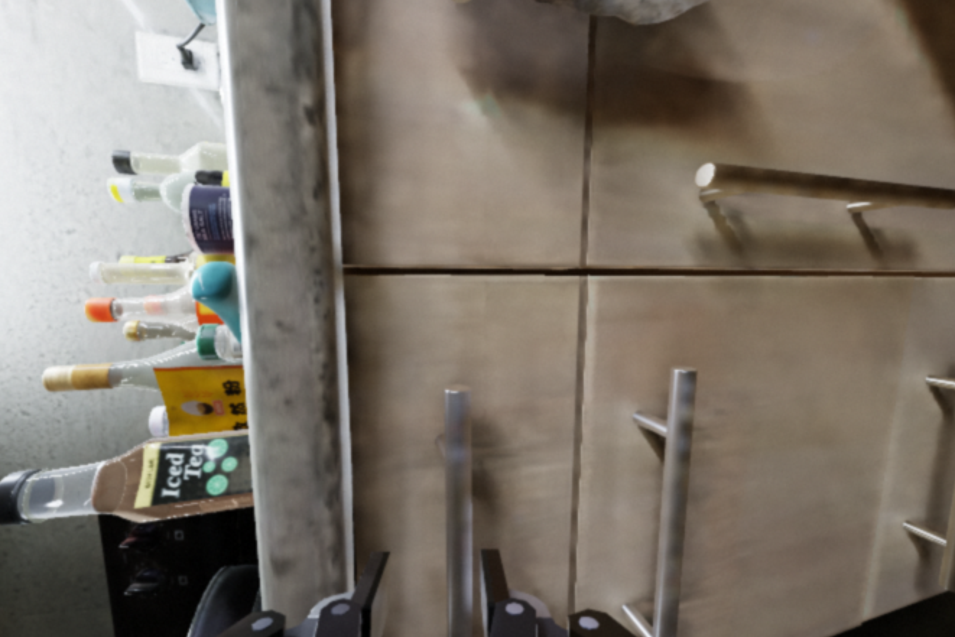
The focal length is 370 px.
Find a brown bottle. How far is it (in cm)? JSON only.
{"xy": [198, 477], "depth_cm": 29.3}
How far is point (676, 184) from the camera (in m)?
0.216
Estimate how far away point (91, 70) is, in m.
0.569
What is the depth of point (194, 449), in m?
0.300
